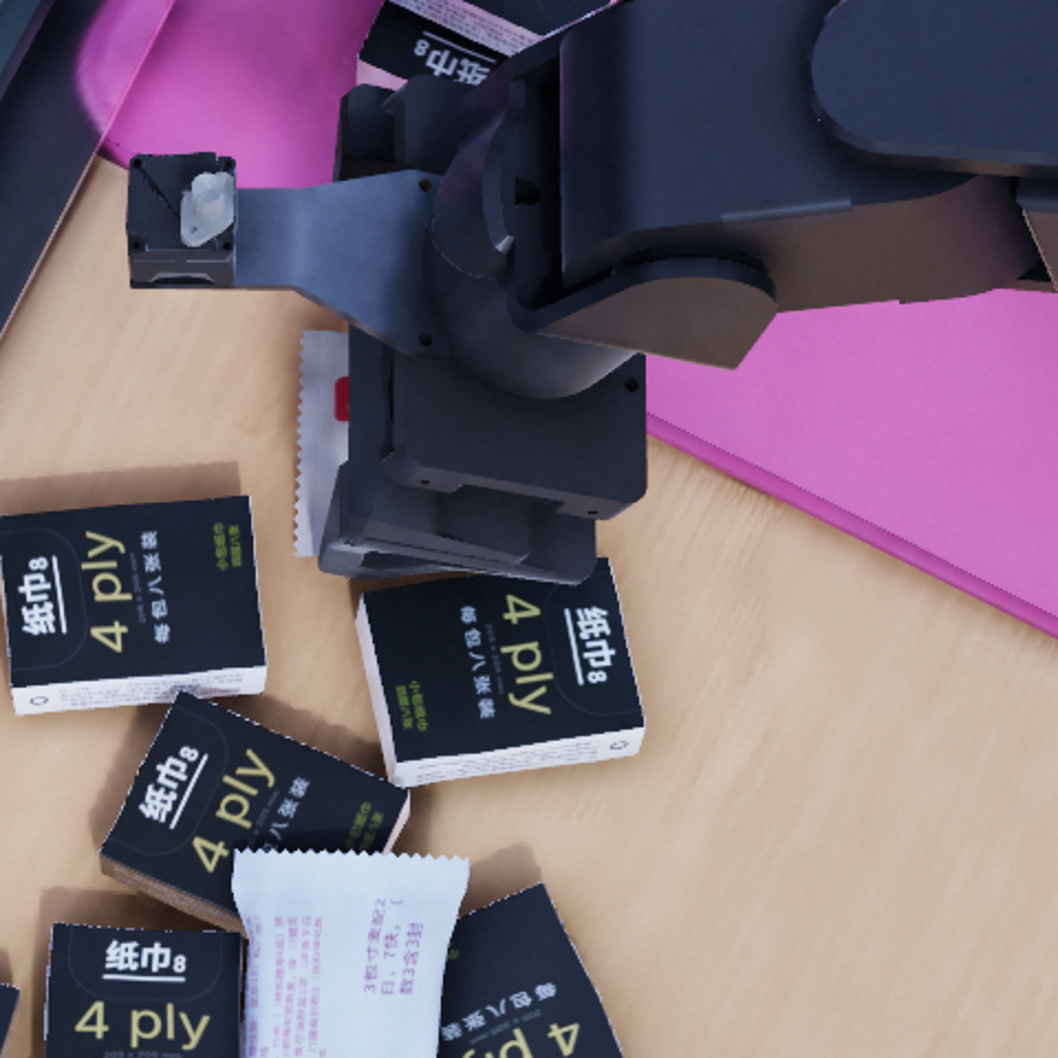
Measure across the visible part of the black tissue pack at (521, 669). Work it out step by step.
Physical size ~ 6.5 cm
Edges: (370, 690), (630, 655)
Size in pixels = sqrt((630 - 370)**2 + (690 - 655)**2) = 262 px
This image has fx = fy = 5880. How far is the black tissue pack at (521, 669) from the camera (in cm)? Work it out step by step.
Depth = focal length * physical size / size in pixels = 5880 * 6.5 / 262 = 145.9 cm
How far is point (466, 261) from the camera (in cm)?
136.8
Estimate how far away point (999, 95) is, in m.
1.283
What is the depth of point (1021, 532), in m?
1.492
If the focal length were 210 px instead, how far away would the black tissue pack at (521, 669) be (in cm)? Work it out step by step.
Depth = focal length * physical size / size in pixels = 210 * 6.5 / 262 = 5.2 cm
